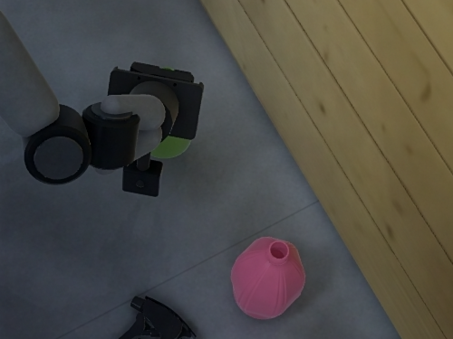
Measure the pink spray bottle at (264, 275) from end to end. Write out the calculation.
Actual size ≈ 8.6 cm
Opposite edges: (242, 253), (292, 302)
Apparent size = sqrt((292 - 242)^2 + (302 - 253)^2) = 70 px
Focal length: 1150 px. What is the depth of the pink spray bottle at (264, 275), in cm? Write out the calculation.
Depth = focal length * actual size / apparent size = 1150 * 8.6 / 70 = 141.3 cm
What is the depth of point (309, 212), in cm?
147.8
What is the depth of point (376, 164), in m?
1.31
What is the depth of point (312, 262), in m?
1.44
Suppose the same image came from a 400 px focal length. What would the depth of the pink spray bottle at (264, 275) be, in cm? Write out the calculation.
Depth = focal length * actual size / apparent size = 400 * 8.6 / 70 = 49.1 cm
